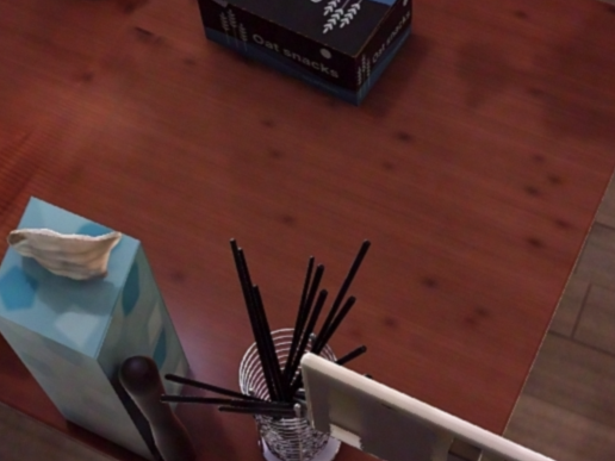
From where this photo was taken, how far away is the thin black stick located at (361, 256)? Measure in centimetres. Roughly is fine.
It's roughly 80 centimeters from the lens.

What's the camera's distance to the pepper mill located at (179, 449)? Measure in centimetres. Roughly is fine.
I'd estimate 95 centimeters.

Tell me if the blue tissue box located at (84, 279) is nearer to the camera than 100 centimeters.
Yep

